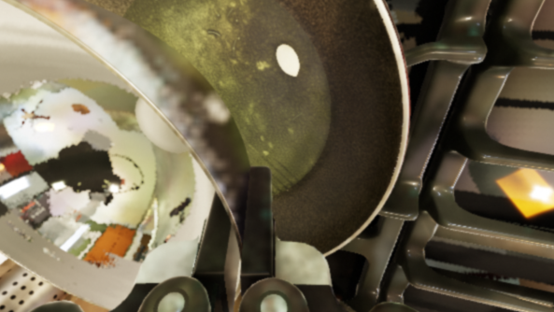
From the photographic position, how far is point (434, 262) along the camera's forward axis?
0.262 metres

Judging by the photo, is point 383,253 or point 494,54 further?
point 383,253

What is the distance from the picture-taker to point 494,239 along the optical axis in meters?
0.206

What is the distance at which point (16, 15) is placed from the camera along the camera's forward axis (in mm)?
78

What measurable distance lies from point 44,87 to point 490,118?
25.1 centimetres

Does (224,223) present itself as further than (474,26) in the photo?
No

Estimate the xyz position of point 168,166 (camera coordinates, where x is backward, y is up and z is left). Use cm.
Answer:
(-13.9, -0.6, 5.7)

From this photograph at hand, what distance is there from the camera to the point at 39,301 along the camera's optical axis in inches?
15.98

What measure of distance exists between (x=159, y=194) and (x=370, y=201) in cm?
11.0

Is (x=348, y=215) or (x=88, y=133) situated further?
(x=348, y=215)

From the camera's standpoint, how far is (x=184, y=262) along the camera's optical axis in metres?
0.058

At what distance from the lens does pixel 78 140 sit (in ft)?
0.416

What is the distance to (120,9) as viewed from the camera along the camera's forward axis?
0.142 m

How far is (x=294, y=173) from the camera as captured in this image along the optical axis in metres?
0.172

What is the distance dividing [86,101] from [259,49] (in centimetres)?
8.5

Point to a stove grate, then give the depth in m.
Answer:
(503, 43), 0.132 m

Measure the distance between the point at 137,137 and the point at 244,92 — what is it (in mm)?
61

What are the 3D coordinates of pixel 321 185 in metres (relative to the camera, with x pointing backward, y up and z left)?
(-0.166, -0.018, -0.027)
